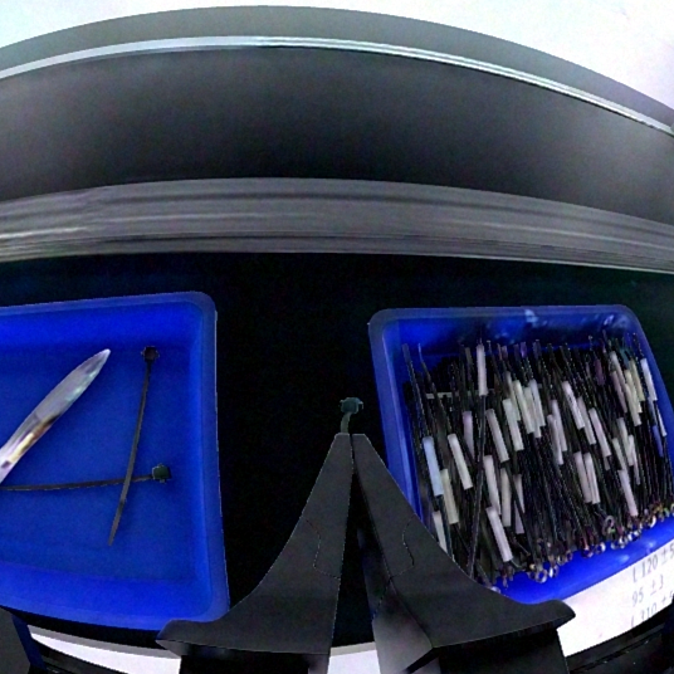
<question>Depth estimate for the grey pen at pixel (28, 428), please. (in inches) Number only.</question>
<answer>6.9</answer>
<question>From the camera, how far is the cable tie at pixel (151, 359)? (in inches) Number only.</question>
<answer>8.5</answer>
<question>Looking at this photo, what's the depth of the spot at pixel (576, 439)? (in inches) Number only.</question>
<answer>8.4</answer>
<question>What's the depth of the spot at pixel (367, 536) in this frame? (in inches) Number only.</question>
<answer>3.6</answer>
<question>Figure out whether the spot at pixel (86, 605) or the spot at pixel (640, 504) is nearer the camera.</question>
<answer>spot at pixel (86, 605)</answer>
